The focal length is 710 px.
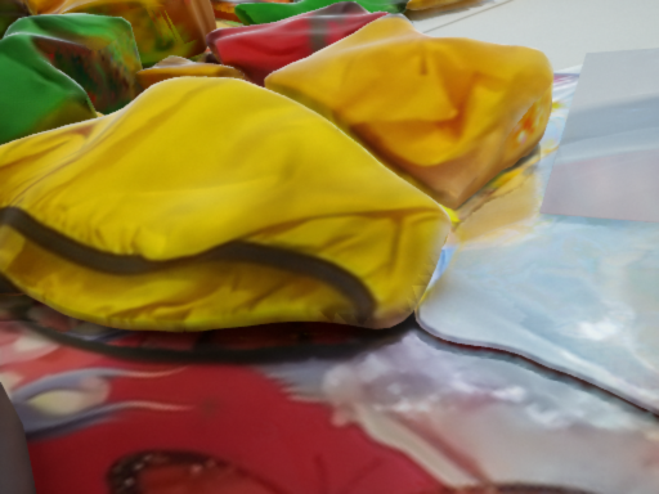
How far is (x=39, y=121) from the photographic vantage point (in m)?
0.40

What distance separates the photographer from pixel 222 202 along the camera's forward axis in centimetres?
29.0

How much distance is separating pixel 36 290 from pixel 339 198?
0.461 ft

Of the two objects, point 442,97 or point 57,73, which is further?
point 57,73

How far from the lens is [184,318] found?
264 mm

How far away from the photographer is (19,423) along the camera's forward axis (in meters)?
0.24

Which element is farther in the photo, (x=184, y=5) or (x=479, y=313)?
(x=184, y=5)

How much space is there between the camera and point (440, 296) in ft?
0.83

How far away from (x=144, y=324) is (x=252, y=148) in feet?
0.30

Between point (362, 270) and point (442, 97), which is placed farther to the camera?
point (442, 97)

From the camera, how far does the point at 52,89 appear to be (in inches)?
15.75

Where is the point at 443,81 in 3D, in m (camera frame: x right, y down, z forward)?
(0.050, -0.073, 0.312)

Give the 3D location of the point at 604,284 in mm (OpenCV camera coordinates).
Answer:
(94, 13, 242)

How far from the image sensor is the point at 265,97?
0.34 m

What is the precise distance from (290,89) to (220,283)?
0.12 meters

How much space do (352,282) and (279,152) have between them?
0.260ft

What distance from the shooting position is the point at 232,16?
74.9 cm
